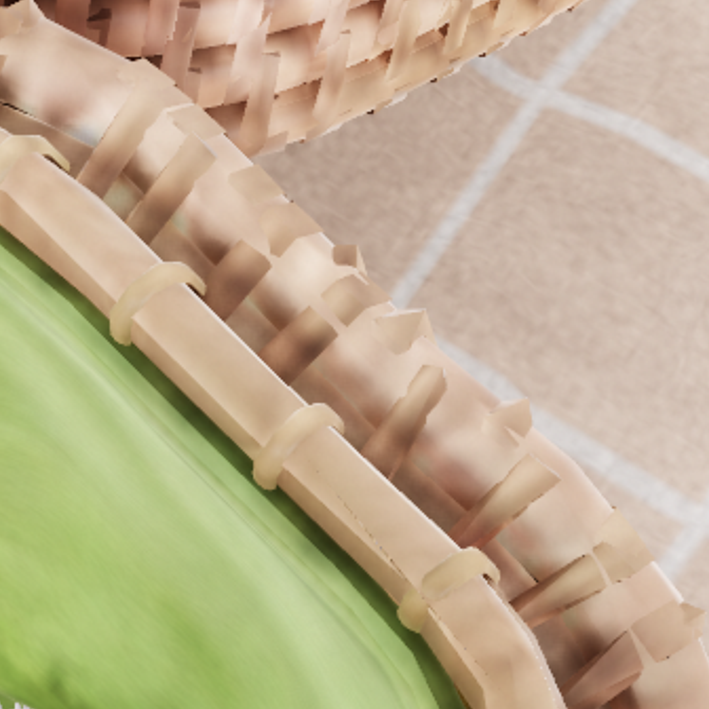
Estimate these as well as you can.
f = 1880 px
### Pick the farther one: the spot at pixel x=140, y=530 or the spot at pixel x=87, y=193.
spot at pixel x=140, y=530

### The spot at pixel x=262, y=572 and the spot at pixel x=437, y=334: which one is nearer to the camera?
spot at pixel x=262, y=572

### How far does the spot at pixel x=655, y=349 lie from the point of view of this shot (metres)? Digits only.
0.239

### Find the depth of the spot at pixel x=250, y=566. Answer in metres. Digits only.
0.124

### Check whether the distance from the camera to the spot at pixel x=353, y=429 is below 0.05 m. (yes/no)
no

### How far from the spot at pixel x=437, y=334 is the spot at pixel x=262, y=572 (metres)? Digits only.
0.122

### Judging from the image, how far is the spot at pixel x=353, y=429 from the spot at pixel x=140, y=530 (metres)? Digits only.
0.045

